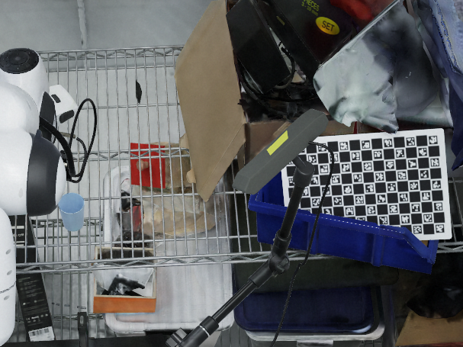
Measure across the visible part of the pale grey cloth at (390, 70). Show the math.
Actual span ≈ 21.0 cm
Opposite edges: (335, 120), (422, 42)
Apparent span = √((422 − 335)² + (120 − 42)²) = 117 px
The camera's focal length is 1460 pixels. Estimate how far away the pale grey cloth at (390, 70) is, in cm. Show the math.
Distance from the camera = focal length × actual span ÷ apparent span = 1460 × 21.0 ÷ 117 = 262.1 cm
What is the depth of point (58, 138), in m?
2.364
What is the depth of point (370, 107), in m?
2.577
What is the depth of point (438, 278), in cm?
317.2
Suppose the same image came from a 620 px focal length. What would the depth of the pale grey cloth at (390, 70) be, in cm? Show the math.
Distance from the camera = focal length × actual span ÷ apparent span = 620 × 21.0 ÷ 117 = 111.3 cm
